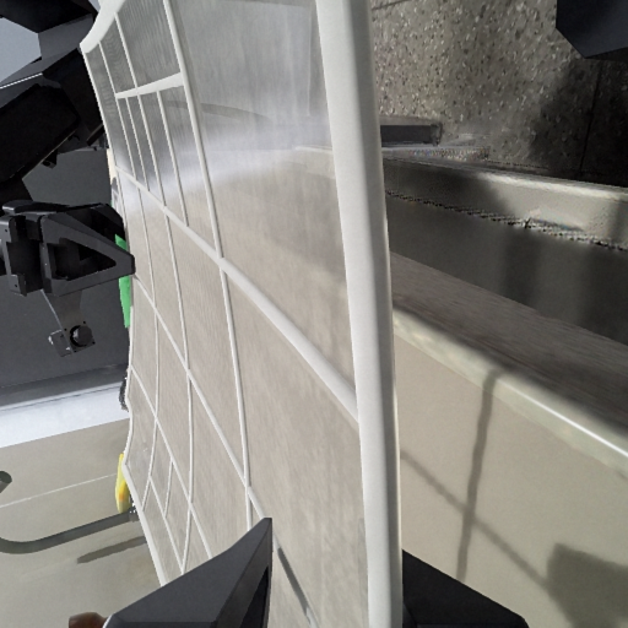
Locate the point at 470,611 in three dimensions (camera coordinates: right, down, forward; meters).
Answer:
(0.027, 0.051, 0.089)

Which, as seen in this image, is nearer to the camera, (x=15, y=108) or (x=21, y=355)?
(x=15, y=108)

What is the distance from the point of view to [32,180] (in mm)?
1097

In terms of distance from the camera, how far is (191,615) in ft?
0.284

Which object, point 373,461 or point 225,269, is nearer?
point 373,461

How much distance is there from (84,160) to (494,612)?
1.233 m

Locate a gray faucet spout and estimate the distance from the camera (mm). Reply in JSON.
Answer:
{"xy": [98, 524], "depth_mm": 830}

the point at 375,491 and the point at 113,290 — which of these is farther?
the point at 113,290

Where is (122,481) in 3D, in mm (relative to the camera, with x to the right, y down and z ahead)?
(-335, 292, 897)

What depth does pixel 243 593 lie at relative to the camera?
107 mm

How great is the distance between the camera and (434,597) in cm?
9.4

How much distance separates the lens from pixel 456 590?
0.322ft

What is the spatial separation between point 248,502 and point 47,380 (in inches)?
48.70

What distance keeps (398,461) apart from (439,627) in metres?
0.033

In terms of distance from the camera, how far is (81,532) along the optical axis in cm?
81.8

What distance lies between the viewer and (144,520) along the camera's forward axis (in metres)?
0.401

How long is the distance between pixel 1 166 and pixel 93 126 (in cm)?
14.0

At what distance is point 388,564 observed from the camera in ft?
0.259
